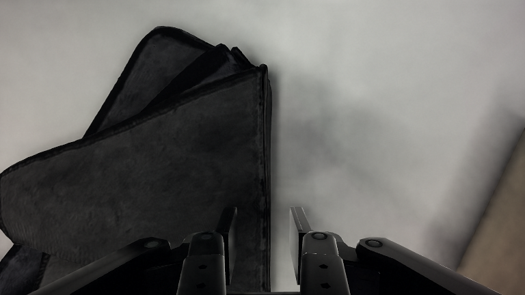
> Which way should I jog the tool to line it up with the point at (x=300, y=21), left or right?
right
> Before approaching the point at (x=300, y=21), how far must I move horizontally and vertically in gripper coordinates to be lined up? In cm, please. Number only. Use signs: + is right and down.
[2.9, -12.4]
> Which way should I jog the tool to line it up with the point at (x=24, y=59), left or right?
left
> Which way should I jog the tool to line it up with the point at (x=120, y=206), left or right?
left
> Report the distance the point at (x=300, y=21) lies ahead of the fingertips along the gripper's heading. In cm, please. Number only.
9.5
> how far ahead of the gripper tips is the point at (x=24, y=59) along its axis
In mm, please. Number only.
94
